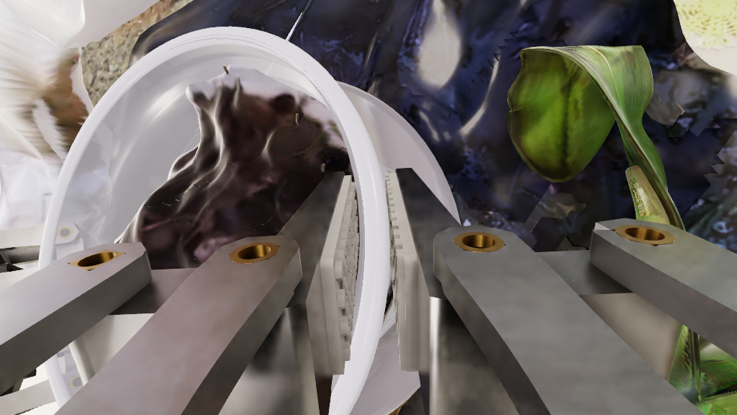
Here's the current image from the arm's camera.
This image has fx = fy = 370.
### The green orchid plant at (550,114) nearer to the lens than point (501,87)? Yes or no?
Yes.

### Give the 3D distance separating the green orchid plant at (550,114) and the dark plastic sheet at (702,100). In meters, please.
0.080 m.

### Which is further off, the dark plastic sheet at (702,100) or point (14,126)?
Point (14,126).

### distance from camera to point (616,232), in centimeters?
4.6 cm.

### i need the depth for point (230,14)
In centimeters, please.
28.0 cm.

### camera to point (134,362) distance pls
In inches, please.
1.1 in.

